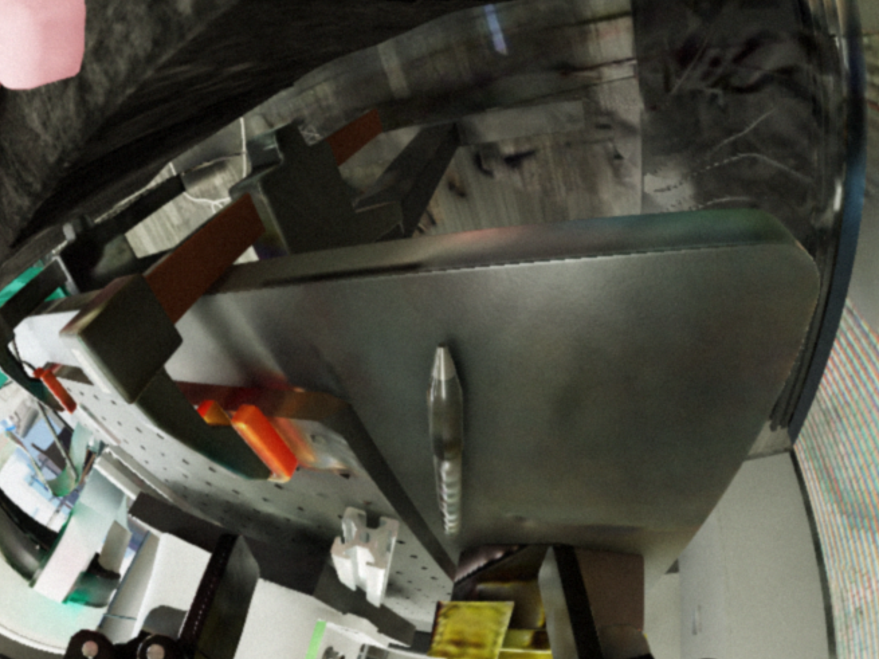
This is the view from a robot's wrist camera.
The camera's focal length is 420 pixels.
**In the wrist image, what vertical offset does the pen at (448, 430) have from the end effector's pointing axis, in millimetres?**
25 up

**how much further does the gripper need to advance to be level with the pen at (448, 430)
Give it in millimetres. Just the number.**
21

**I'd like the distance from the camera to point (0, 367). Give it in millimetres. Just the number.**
168

